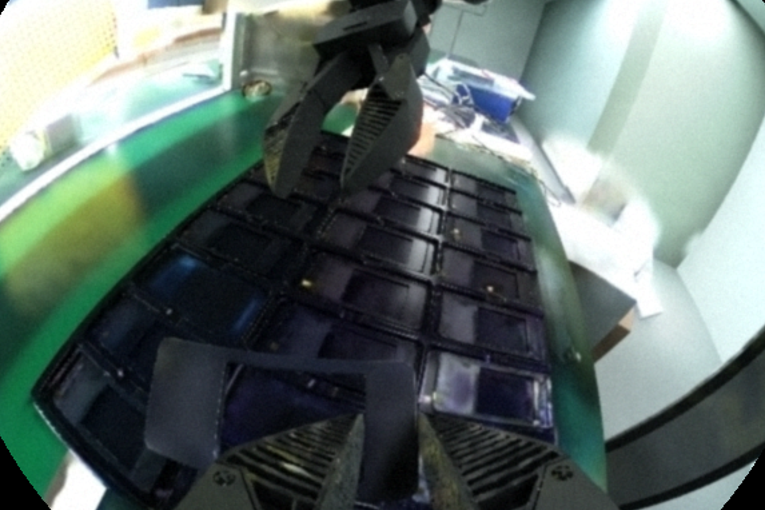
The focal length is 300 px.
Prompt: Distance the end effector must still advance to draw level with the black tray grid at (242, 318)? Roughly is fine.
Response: 12 cm along the approach axis.

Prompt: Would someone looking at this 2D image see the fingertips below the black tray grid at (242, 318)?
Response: Yes.

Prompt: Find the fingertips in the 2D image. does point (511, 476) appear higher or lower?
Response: Point (511, 476) is lower in the 2D image.

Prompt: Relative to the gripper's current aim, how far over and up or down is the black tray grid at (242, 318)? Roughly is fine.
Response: Just 11 cm to the left and 1 cm up.

